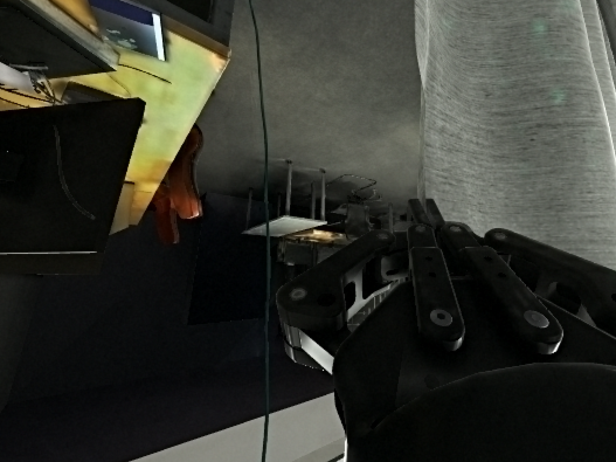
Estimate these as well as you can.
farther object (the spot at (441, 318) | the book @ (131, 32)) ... The book @ (131, 32).
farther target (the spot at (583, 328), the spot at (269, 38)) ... The spot at (269, 38).
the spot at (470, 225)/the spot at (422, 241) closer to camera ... The spot at (422, 241).
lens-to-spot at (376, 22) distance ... 55.3 in.
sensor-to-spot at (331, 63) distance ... 69.7 in.
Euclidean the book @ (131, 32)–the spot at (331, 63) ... 52.7 in.
